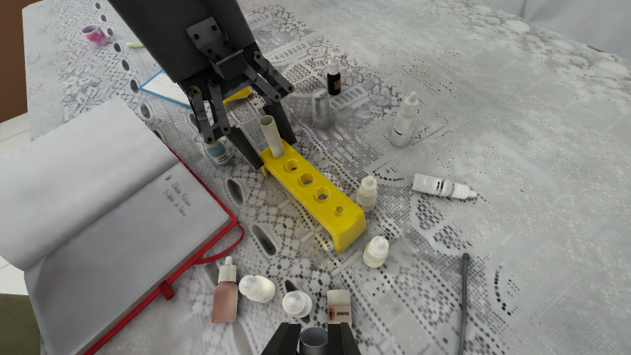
Determine, in the wrist camera frame, whether the TCP must shift up or down to point straight at the open notebook at [114, 212]. Answer: Up.
In the tool frame, what's the up-or-down component of the offset to the yellow test tube rack at [352, 216] from the tool axis? Answer: Just 75 millimetres up.
How far up or down in the gripper frame must the TCP shift to be aligned with the white dropper bottle at [427, 182]? Answer: 119 millimetres up in the wrist view.
